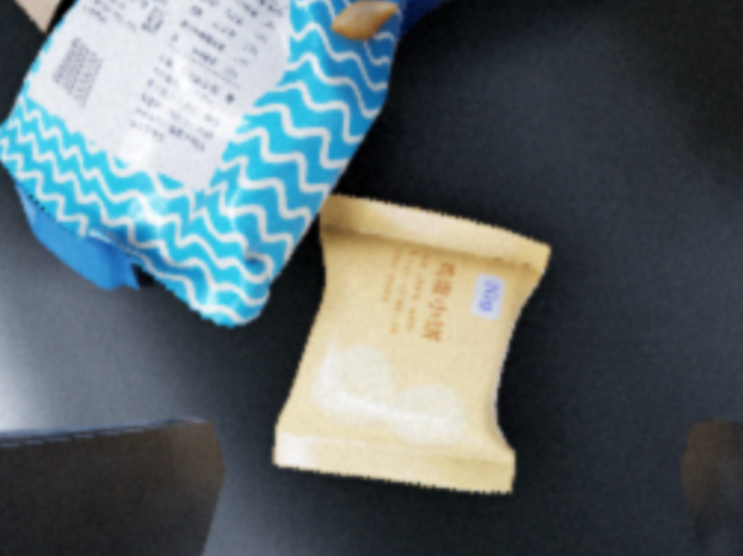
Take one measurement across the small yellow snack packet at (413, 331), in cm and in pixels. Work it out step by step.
True size: about 7.4 cm
Edges: (390, 479), (433, 213)
Size in pixels = sqrt((433 - 390)^2 + (479 - 213)^2) = 269 px
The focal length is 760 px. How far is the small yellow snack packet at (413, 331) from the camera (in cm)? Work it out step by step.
Distance = focal length * true size / size in pixels = 760 * 7.4 / 269 = 20.9 cm
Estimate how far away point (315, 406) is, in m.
0.197
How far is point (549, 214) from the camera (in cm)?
22.9
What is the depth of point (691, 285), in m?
0.229
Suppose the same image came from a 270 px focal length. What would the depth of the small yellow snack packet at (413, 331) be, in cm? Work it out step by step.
Distance = focal length * true size / size in pixels = 270 * 7.4 / 269 = 7.4 cm
